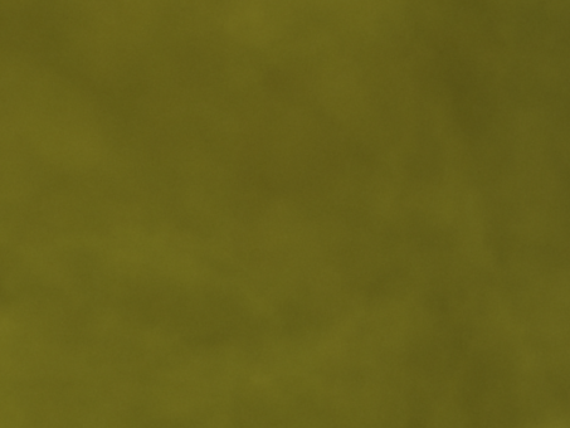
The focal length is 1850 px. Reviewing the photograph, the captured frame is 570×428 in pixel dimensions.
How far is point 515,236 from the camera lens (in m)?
0.071

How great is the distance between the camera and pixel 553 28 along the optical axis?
0.069m

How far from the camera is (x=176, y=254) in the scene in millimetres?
73

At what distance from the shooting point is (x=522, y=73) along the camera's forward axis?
0.070 metres

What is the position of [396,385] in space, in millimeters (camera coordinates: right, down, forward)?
(4, 7, 74)

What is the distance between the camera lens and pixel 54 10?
0.070 m

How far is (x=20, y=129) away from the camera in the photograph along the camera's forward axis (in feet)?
0.237

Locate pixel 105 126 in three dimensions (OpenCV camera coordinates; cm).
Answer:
(-0.7, -0.3, 7.2)

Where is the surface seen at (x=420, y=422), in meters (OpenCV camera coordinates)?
(0.005, 0.008, 0.074)

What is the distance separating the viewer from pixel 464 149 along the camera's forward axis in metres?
0.070

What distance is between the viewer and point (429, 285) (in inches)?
2.84

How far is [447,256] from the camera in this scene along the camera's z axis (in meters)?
0.072
